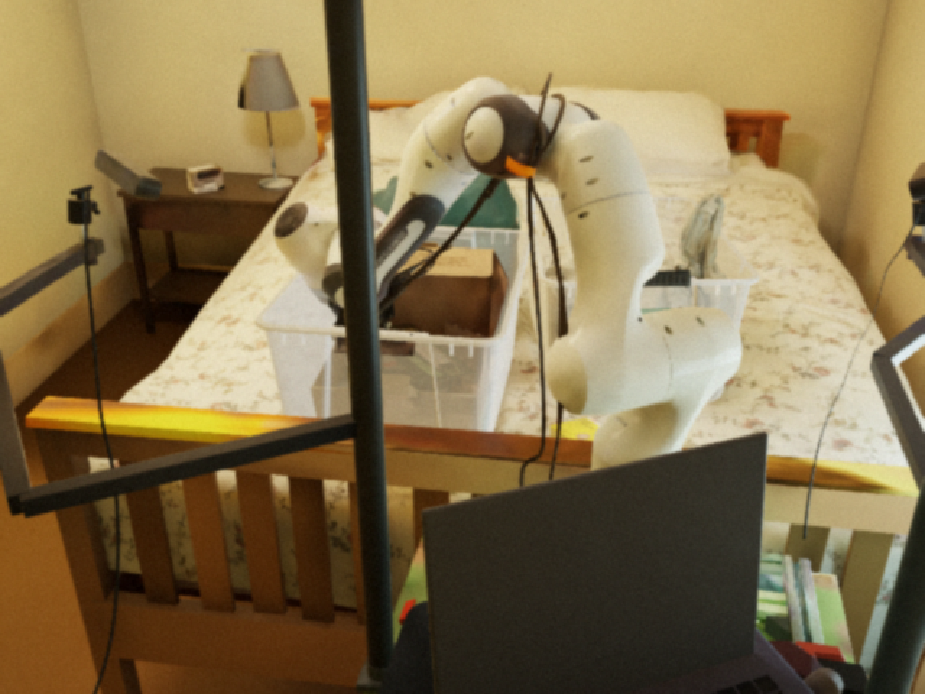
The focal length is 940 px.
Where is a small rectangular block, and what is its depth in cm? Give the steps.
Location: (201, 178)
Endpoints: (188, 181), (223, 176)
Apparent size = sqrt((223 - 188)**2 + (181 - 176)**2) = 35 px
True size ~ 12.7 cm
Distance from the camera = focal length * true size / apparent size = 940 * 12.7 / 35 = 341.1 cm
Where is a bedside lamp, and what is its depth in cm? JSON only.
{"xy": [263, 78], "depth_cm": 323.6}
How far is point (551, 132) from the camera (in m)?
1.147
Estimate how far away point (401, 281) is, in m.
1.561
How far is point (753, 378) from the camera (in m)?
1.816
